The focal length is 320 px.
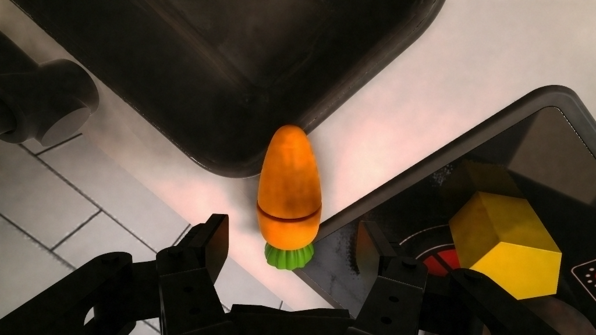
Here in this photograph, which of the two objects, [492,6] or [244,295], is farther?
[244,295]

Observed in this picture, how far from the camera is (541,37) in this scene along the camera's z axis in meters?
0.13

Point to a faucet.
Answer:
[59,89]

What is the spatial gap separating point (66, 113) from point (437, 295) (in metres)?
0.20

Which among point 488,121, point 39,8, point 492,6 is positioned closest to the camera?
point 492,6

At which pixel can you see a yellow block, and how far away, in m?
(507, 231), 0.144 m

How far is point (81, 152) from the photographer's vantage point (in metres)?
0.21

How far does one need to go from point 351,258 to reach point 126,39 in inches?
8.16

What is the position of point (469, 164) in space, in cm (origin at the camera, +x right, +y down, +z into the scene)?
(9.0, -0.1, 16.5)

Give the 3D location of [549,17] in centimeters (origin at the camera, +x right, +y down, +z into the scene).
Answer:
(10.3, -6.2, 13.0)

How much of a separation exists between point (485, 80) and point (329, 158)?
86mm

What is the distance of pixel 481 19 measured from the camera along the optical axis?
0.14 m

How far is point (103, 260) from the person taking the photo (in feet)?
0.32

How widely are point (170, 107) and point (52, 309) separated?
0.481 ft

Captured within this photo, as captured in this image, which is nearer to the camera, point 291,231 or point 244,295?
point 291,231

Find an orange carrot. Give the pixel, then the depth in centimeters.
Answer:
[280,168], 15.8 centimeters

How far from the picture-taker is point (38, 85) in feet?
0.55

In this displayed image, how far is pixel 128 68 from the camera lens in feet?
0.64

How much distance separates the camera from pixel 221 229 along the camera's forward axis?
0.14m

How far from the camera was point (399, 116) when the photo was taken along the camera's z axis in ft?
0.54
